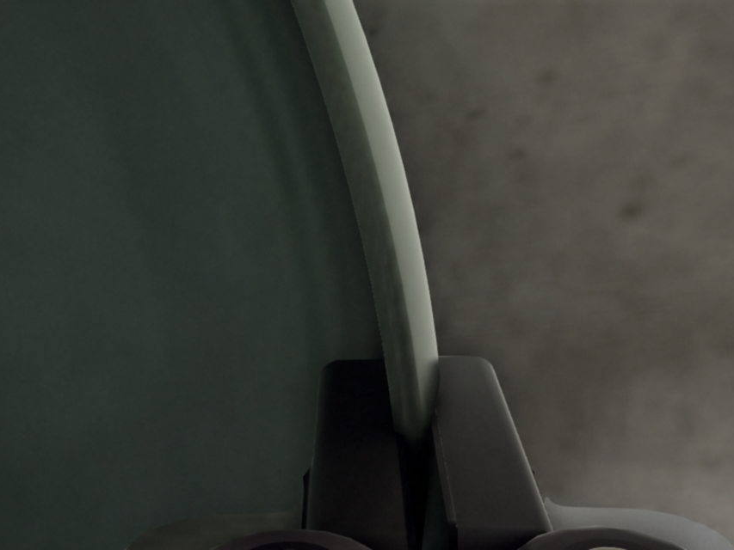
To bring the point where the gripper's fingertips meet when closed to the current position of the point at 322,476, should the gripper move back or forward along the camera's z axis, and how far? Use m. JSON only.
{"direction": "back", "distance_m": 0.029}

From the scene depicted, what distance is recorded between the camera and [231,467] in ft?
0.41

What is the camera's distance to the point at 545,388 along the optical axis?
0.12m

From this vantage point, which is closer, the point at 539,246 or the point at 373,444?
the point at 373,444

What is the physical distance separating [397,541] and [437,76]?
7.1 centimetres

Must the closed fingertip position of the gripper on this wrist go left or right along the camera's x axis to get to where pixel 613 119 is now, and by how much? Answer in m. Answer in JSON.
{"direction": "right", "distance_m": 0.023}

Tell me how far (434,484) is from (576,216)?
5.1 cm

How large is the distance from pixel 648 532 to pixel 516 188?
0.06m

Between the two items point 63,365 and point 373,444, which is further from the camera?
point 63,365

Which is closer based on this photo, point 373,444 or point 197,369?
point 373,444

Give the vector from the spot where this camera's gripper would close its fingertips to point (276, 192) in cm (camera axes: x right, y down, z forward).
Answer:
(-1.4, -2.7, 1.2)

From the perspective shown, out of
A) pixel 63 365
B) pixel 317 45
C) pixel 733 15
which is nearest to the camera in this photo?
pixel 317 45

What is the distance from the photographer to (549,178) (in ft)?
0.39

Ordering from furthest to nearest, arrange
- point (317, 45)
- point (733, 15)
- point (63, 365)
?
1. point (63, 365)
2. point (733, 15)
3. point (317, 45)

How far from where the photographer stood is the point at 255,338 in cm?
12.0

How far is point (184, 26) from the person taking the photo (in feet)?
0.37

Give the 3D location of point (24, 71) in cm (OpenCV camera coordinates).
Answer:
(-4.1, -2.5, 12.5)

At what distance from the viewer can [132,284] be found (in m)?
0.13

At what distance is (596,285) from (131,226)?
55 millimetres

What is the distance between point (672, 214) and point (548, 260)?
0.049ft

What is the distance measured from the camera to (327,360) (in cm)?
11.2

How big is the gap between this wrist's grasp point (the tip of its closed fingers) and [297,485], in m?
0.03

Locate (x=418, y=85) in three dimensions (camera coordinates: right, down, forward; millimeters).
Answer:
(6, -22, 122)

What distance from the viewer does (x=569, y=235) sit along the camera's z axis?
118 mm

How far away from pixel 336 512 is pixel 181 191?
0.06 meters

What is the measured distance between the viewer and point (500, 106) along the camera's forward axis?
11.8cm

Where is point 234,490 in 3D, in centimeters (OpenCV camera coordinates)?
(-1.6, 2.6, 12.7)
